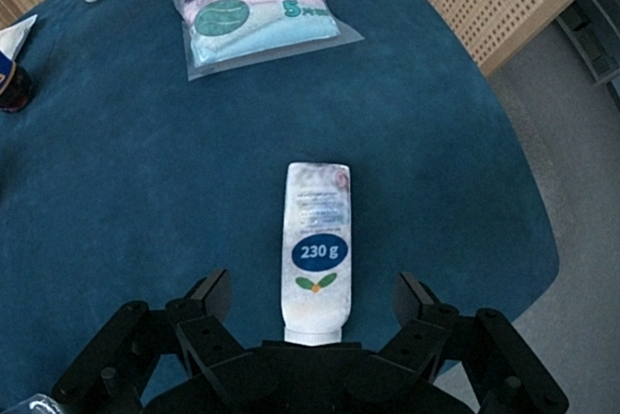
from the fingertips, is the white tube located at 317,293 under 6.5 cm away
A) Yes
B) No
A

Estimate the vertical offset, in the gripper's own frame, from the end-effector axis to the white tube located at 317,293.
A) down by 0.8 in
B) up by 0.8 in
A

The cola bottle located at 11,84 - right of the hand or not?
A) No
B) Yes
A

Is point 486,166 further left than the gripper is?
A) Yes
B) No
B

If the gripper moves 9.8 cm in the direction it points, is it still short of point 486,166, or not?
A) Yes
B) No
A

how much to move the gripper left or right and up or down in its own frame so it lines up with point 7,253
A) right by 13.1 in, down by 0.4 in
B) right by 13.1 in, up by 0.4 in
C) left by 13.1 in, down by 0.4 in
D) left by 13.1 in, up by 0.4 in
C

